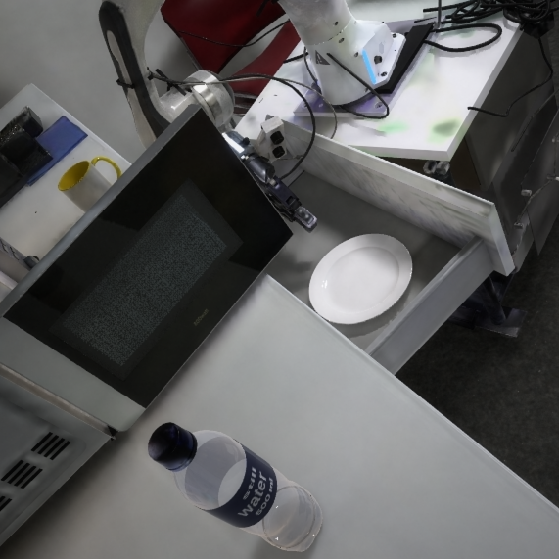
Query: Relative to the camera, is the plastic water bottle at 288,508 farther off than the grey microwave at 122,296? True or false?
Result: false
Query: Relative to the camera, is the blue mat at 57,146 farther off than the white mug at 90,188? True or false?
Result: true
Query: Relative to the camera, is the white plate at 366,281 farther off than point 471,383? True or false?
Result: false
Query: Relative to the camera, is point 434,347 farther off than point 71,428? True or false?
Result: true
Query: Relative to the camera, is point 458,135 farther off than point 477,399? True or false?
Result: false
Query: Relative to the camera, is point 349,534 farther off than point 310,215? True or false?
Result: false
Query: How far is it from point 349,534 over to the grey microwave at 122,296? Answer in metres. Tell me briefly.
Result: It comes to 0.362 metres.
